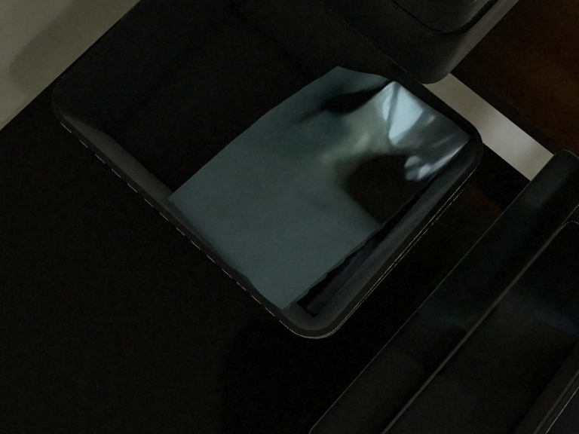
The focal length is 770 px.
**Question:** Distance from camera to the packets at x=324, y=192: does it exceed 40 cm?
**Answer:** yep

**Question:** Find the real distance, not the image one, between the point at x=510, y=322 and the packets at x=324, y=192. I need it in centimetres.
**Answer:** about 19.6 cm

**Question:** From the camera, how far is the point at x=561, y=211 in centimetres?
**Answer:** about 71.5 cm

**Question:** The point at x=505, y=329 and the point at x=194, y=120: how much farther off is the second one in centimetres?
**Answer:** about 12.8 cm

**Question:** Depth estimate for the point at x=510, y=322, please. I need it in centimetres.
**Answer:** about 66.6 cm

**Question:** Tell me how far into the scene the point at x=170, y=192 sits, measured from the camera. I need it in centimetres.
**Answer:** about 76.0 cm

